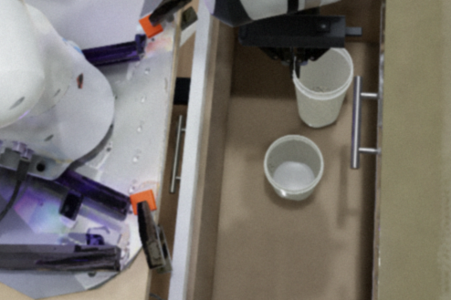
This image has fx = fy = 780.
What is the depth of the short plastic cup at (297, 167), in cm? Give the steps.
Physical size ≈ 9.0 cm
Edge pixels: (264, 167), (322, 167)
Apparent size = 322 - 264 = 58 px
Depth = focal length * physical size / apparent size = 780 * 9.0 / 58 = 121.0 cm
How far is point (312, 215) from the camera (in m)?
1.303
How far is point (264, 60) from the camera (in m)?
1.398
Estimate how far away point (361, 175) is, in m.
1.311
